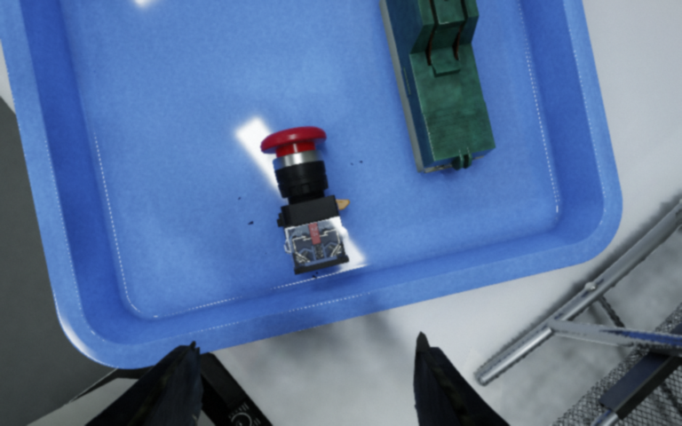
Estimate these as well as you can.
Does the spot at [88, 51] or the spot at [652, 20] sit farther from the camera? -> spot at [652, 20]
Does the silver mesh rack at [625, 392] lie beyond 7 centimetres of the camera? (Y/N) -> Y
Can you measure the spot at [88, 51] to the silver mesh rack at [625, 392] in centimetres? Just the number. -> 33.7
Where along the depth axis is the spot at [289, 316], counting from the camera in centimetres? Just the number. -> 18.8
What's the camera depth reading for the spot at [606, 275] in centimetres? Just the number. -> 22.3
